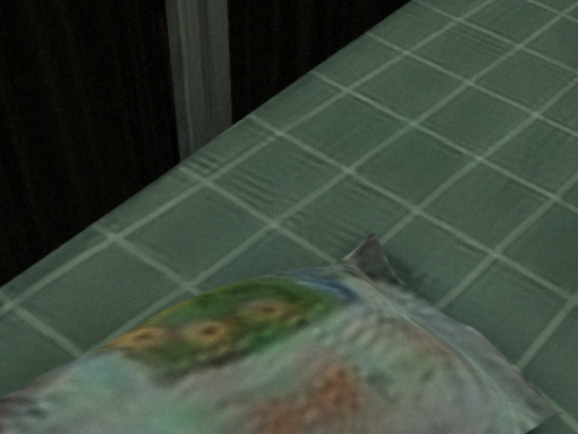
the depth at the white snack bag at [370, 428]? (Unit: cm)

It's roughly 25.3 cm from the lens.

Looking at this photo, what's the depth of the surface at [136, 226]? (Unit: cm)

It's 36.8 cm away.

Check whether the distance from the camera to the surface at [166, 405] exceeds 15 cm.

yes

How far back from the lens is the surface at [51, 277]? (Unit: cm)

Somewhere near 34.6 cm.

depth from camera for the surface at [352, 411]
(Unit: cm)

Approximately 25.3 cm.

